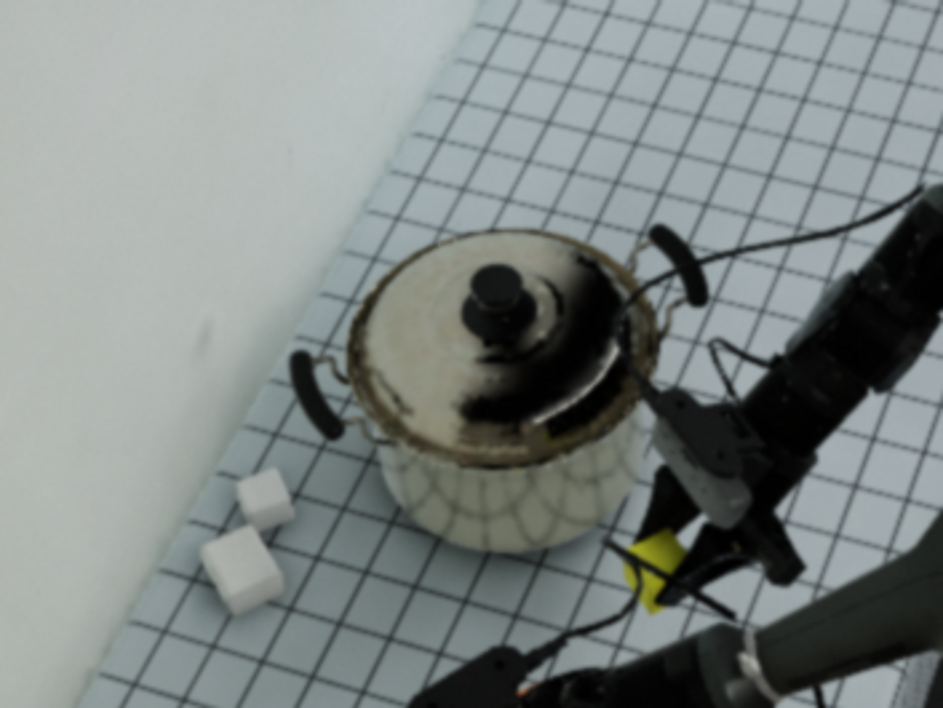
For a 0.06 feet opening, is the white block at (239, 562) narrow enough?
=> no
